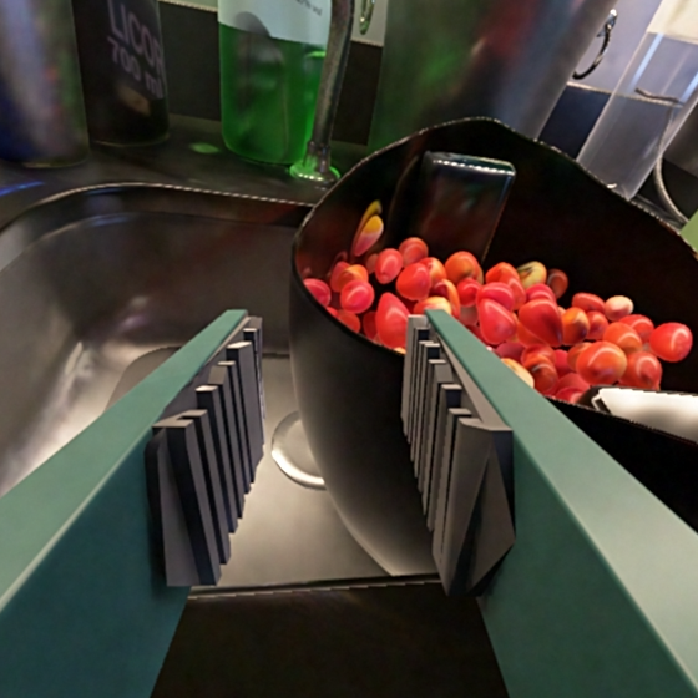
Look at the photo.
Using the gripper's own axes, the move from the fingertips to the shaker tin at (1, 8) is 8.1 inches to the left, 5.4 inches up and 8.9 inches forward.
The lateral offset of the tap at (309, 171) from the gripper fingertips is 1.2 inches to the left.
Right now, the point at (99, 256) is 12.8 inches from the gripper tips.
The fingertips would draw even with the tap at (309, 171) after a forward move of 13.6 inches.
Taken left-right from the claw, the point at (570, 266) is located 7.3 inches to the right.
The approach-axis offset between the TCP and the point at (570, 266) is 9.9 inches.
To line the gripper up with the tap at (309, 171) in its own frame, it must move 2.1 inches up.
